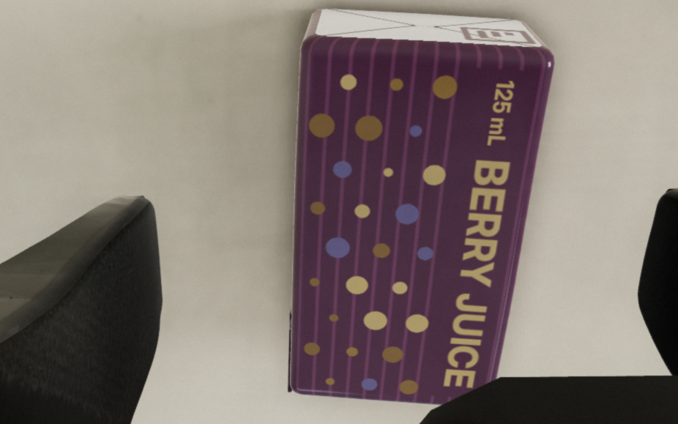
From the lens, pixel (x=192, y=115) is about 183 millimetres away.
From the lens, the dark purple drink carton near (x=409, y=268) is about 161 millimetres away.
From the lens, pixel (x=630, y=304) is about 201 millimetres away.
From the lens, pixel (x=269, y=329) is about 211 millimetres away.
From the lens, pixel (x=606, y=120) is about 178 millimetres away.
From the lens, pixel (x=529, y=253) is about 195 millimetres away.
